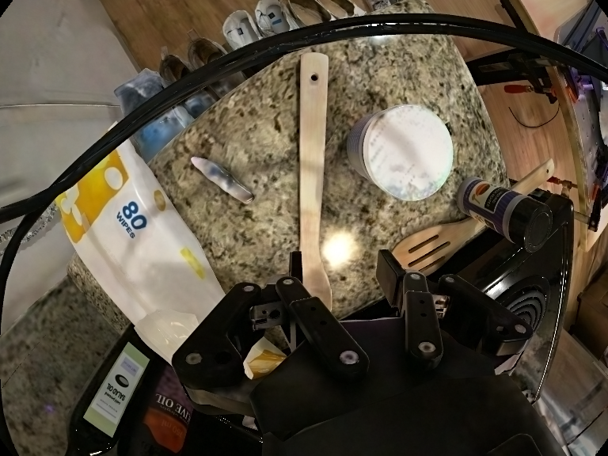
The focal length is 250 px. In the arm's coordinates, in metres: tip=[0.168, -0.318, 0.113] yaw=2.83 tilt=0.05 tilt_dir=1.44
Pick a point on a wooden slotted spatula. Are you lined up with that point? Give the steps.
Wooden slotted spatula: at (450, 233)
Going straight down, the gripper lands at: (324, 219)
Offset right in the image ≈ 0.145 m
Offset up in the image ≈ -0.013 m
Image right, in the arm's axes = (cos(yaw), sin(yaw)) = (cos(2.83), sin(2.83)) = (-0.952, 0.307)
Image up, in the arm's axes = (-sin(yaw), cos(yaw)) = (-0.307, -0.952)
Move = offset right · image right + offset up · image up = 0.145 · (-0.952, 0.307) + (-0.013) · (-0.307, -0.952) = (-0.134, 0.057) m
Goal = tip + move = (0.168, -0.318) + (-0.134, 0.057) = (0.034, -0.261) m
Distance to move = √((-0.134)² + 0.057²) = 0.146 m
Lined up (within 0.02 m)? 0.146 ≥ 0.02, so no
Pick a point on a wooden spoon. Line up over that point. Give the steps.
Wooden spoon: at (307, 184)
Going straight down, the gripper lands at: (324, 219)
Offset right in the image ≈ -0.017 m
Offset up in the image ≈ 0.037 m
Image right, in the arm's axes = (cos(yaw), sin(yaw)) = (cos(2.83), sin(2.83)) = (-0.952, 0.307)
Image up, in the arm's axes = (-sin(yaw), cos(yaw)) = (-0.307, -0.952)
Move = offset right · image right + offset up · image up = -0.017 · (-0.952, 0.307) + 0.037 · (-0.307, -0.952) = (0.005, -0.040) m
Goal = tip + move = (0.168, -0.318) + (0.005, -0.040) = (0.173, -0.358) m
Distance to move = √(0.005² + (-0.040)²) = 0.040 m
Lined up before the move (within 0.02 m)? 0.040 ≥ 0.02, so no
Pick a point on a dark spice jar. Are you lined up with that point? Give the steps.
Dark spice jar: at (473, 195)
Going straight down, the gripper lands at: (324, 219)
Offset right in the image ≈ 0.151 m
Offset up in the image ≈ 0.037 m
Image right, in the arm's axes = (cos(yaw), sin(yaw)) = (cos(2.83), sin(2.83)) = (-0.952, 0.307)
Image up, in the arm's axes = (-sin(yaw), cos(yaw)) = (-0.307, -0.952)
Move = offset right · image right + offset up · image up = 0.151 · (-0.952, 0.307) + 0.037 · (-0.307, -0.952) = (-0.155, 0.011) m
Goal = tip + move = (0.168, -0.318) + (-0.155, 0.011) = (0.013, -0.307) m
Distance to move = √((-0.155)² + 0.011²) = 0.155 m
Lined up (within 0.02 m)? 0.155 ≥ 0.02, so no
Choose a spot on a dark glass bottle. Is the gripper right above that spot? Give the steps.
Dark glass bottle: at (123, 369)
Going straight down, the gripper lands at: (324, 219)
Offset right in the image ≈ -0.245 m
Offset up in the image ≈ -0.161 m
Image right, in the arm's axes = (cos(yaw), sin(yaw)) = (cos(2.83), sin(2.83)) = (-0.952, 0.307)
Image up, in the arm's axes = (-sin(yaw), cos(yaw)) = (-0.307, -0.952)
Move = offset right · image right + offset up · image up = -0.245 · (-0.952, 0.307) + (-0.161) · (-0.307, -0.952) = (0.283, 0.078) m
Goal = tip + move = (0.168, -0.318) + (0.283, 0.078) = (0.451, -0.240) m
Distance to move = √(0.283² + 0.078²) = 0.294 m
Lined up (within 0.02 m)? 0.294 ≥ 0.02, so no
